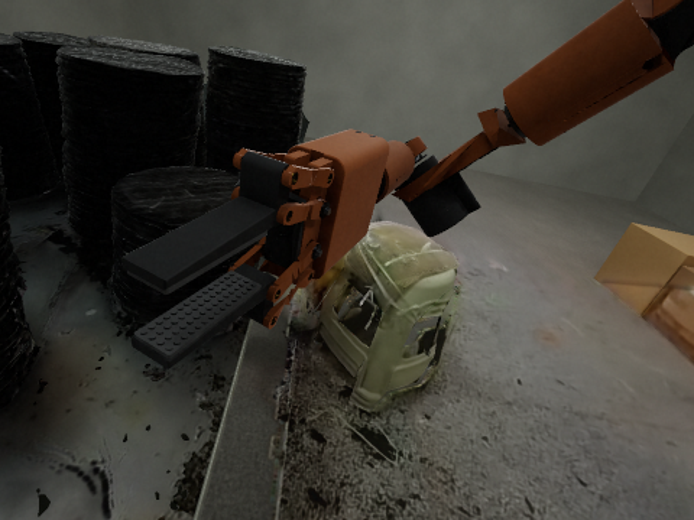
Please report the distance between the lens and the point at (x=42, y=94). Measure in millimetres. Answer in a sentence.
As far as I can tell, the point at (x=42, y=94) is 777 mm from the camera.

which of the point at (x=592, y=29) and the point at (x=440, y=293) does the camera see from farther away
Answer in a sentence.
Looking at the point at (x=592, y=29) and the point at (x=440, y=293), the one further back is the point at (x=440, y=293).

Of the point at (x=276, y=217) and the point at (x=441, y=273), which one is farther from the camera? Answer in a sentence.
Depth comparison of the point at (x=441, y=273) and the point at (x=276, y=217): the farther is the point at (x=441, y=273).

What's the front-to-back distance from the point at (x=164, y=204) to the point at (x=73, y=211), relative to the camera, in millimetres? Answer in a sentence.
With the point at (x=164, y=204) set to zero depth, the point at (x=73, y=211) sits at 187 mm.

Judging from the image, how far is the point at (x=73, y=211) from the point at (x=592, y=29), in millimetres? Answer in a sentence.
The vector from the point at (x=73, y=211) to the point at (x=592, y=29) has a length of 767 mm.

